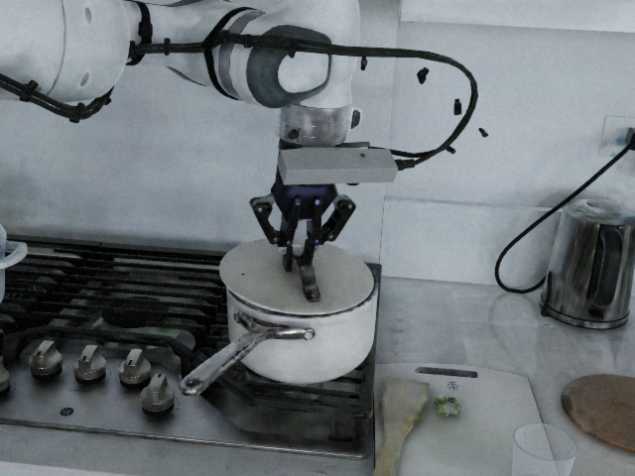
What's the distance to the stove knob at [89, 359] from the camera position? Approx. 96.9 cm
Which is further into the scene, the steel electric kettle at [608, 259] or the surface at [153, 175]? The surface at [153, 175]
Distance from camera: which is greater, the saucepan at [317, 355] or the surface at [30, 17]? The saucepan at [317, 355]
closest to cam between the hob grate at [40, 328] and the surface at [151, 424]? The surface at [151, 424]
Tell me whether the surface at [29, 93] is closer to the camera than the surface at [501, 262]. Yes
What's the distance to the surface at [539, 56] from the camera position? Approx. 126.0 cm
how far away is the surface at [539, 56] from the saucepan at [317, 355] Approx. 69.0 cm
